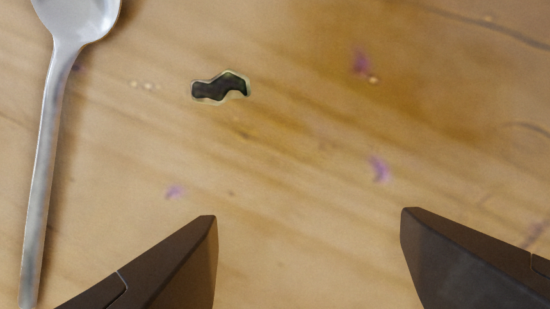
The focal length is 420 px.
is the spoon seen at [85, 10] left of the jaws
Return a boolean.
True
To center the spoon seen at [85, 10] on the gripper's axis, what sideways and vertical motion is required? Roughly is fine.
Left 7 centimetres / up 5 centimetres.
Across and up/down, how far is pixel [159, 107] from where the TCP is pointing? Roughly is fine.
Left 5 centimetres / up 2 centimetres.
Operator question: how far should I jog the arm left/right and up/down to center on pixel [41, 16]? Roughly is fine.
Left 9 centimetres / up 5 centimetres.
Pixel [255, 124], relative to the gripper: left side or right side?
Left.
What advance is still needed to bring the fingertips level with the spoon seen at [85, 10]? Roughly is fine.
5 centimetres.
